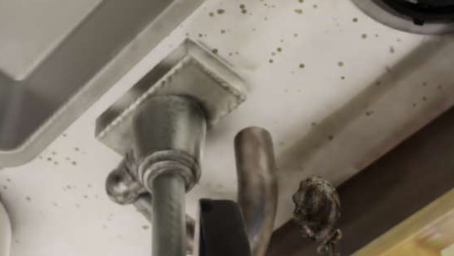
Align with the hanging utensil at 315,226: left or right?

right

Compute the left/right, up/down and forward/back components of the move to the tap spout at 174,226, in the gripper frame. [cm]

right 3.1, down 17.2 and forward 33.0

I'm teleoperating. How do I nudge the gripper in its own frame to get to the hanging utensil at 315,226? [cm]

right 11.7, down 19.4 and forward 37.2

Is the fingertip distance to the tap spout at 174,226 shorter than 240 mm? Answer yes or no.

no

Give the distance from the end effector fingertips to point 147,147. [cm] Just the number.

41.1

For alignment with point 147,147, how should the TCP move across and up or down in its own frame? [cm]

right 1.7 and down 14.7

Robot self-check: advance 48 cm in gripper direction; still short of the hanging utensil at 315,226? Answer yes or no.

no

